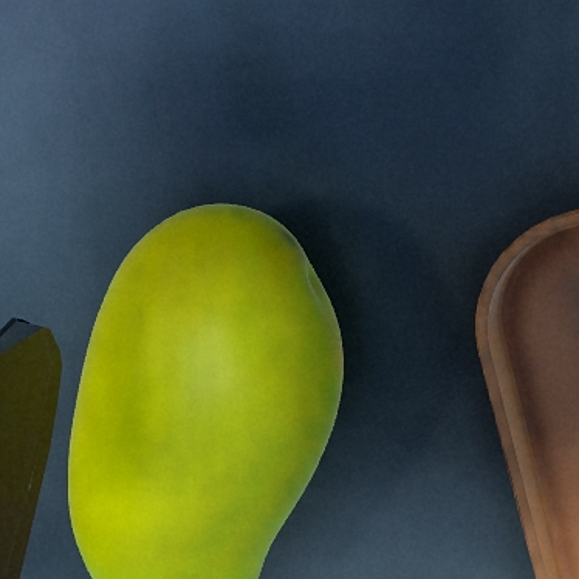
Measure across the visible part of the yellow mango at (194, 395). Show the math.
Real size ≈ 5.9 cm
Edge pixels: (80, 377), (334, 419)
Apparent size = √((334 − 80)² + (419 − 377)²) = 257 px
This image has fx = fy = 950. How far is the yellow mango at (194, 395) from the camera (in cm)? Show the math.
Distance from the camera = focal length × real size / apparent size = 950 × 5.9 / 257 = 21.8 cm
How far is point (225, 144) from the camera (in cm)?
24.9
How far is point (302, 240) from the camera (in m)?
0.25
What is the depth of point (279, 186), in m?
0.25
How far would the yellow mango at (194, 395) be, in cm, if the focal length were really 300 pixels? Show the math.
Distance from the camera = focal length × real size / apparent size = 300 × 5.9 / 257 = 6.9 cm
